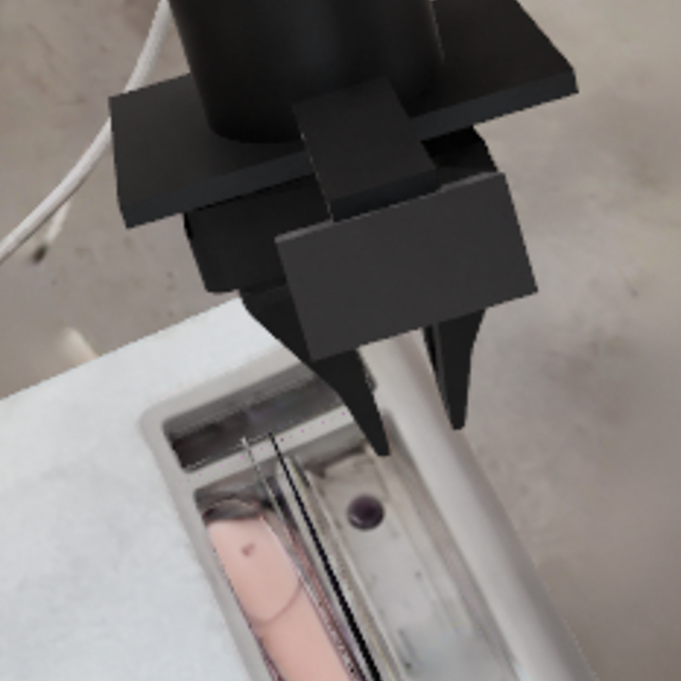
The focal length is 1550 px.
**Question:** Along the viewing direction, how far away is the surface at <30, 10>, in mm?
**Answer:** 1557 millimeters

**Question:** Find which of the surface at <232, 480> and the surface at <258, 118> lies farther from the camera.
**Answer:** the surface at <232, 480>

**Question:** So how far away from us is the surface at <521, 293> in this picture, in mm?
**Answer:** 276 millimeters

